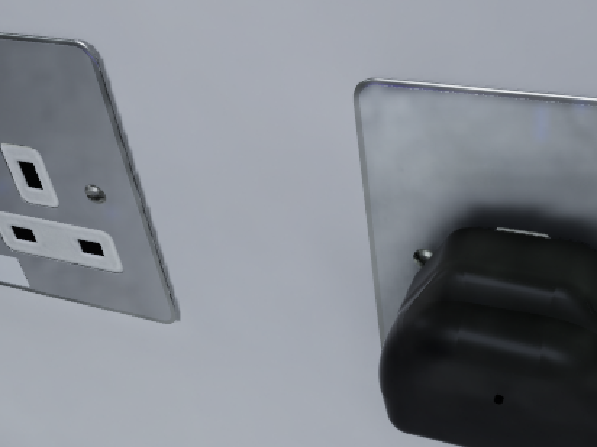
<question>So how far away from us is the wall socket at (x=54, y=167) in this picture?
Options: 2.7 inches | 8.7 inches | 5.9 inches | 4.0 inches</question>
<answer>8.7 inches</answer>
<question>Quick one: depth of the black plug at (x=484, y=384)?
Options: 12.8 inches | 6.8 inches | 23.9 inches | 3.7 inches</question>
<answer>6.8 inches</answer>
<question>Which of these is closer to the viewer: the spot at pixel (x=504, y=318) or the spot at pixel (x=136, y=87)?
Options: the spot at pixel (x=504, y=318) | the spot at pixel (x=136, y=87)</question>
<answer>the spot at pixel (x=504, y=318)</answer>
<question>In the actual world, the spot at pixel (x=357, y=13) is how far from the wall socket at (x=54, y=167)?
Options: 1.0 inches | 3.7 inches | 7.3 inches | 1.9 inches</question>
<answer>3.7 inches</answer>
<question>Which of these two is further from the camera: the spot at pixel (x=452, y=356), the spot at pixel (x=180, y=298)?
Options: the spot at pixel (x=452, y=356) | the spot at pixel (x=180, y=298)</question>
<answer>the spot at pixel (x=180, y=298)</answer>
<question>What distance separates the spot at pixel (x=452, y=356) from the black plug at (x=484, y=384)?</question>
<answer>0.3 inches</answer>
